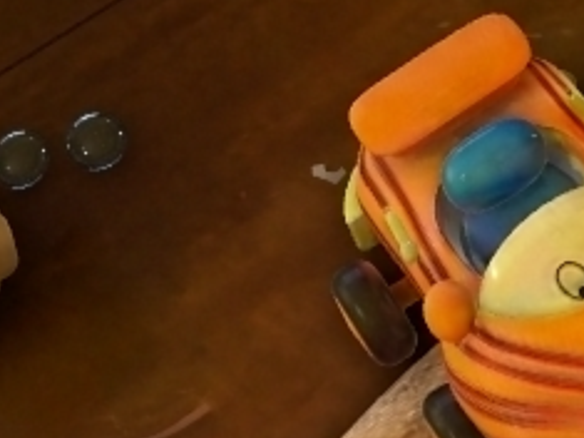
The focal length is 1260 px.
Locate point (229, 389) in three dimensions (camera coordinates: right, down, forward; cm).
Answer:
(-1.6, 4.7, 35.8)

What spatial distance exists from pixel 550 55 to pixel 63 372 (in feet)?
0.552

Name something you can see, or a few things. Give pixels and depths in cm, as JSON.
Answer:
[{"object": "orange toy car", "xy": [577, 225], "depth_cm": 28.0}]

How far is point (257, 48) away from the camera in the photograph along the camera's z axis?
1.291ft

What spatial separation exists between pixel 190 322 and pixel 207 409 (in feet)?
0.085

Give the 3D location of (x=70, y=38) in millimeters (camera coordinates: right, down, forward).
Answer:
(-68, -57, 408)

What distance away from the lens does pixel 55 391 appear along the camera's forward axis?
0.369m

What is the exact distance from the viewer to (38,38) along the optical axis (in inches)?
16.15

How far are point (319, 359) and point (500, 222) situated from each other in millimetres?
73

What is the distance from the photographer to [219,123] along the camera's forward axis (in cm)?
38.7

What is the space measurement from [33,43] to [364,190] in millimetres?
139

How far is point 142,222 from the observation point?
1.250ft

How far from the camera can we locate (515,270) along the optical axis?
28.1 centimetres

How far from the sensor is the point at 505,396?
0.928 feet

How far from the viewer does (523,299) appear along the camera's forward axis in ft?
0.923
